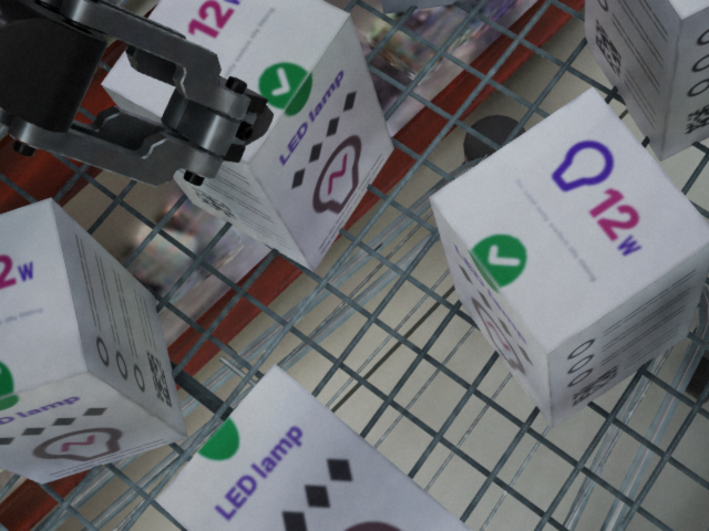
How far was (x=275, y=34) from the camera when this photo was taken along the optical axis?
442mm

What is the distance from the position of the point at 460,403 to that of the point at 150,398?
0.402 feet

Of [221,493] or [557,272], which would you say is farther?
[221,493]

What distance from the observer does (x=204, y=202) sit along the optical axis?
21.22 inches

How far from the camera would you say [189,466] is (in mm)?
454

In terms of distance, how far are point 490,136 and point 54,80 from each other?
0.652 m

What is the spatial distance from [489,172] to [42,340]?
0.158 m

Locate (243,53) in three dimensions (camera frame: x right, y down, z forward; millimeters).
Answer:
(-39, -74, 442)

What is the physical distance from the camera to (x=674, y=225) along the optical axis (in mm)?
397

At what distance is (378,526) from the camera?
43.7 cm

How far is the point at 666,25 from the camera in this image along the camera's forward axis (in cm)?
43.7

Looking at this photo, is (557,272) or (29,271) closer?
(557,272)

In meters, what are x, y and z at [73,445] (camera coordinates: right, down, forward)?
(-0.109, 0.070, 0.487)

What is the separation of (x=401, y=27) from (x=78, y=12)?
0.292m

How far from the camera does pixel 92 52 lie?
0.290 m

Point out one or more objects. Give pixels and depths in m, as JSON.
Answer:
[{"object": "white box", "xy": [548, 277], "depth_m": 0.398}]

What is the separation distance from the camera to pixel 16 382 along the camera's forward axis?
1.365 ft

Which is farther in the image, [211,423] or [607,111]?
[211,423]
